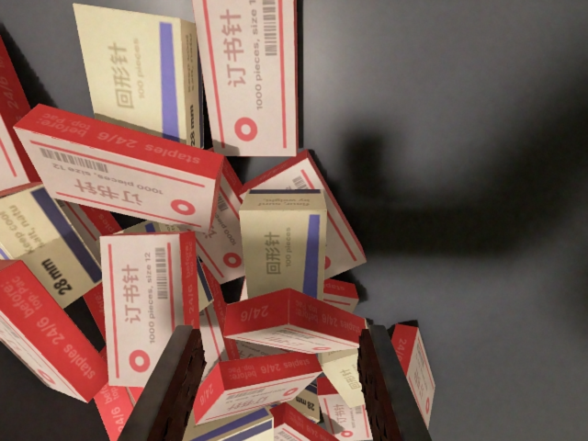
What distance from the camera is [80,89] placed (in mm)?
138

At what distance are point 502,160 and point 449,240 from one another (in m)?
0.050

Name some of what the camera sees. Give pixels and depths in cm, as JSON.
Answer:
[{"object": "red-white box", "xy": [231, 397], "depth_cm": 15.3}]

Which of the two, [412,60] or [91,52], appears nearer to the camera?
[91,52]

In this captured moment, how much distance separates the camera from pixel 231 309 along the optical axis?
0.138m

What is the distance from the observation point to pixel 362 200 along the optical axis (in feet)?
0.531

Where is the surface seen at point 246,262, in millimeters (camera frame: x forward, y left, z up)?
(133, 21, -19)

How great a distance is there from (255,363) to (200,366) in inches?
3.05

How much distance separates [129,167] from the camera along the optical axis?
11.0 cm

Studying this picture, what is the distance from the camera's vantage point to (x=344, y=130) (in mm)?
144

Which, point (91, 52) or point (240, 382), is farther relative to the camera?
point (240, 382)

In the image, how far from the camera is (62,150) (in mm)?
106

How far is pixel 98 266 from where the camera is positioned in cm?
14.6

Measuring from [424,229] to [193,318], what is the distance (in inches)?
5.18

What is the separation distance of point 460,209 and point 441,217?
11mm

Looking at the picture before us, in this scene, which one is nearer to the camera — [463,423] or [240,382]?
[240,382]

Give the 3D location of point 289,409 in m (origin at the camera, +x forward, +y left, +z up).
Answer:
(0.210, 0.003, -0.133)

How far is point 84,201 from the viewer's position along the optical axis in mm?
129
